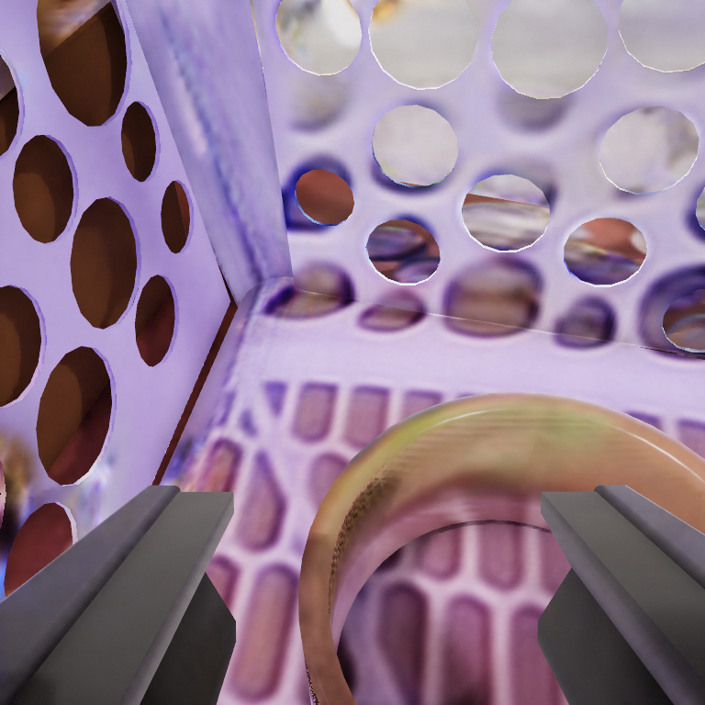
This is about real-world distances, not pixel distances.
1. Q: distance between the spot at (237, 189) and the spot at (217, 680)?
0.163 meters.
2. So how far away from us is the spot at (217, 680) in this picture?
0.090 meters.
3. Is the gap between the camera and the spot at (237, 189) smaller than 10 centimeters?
Nope.
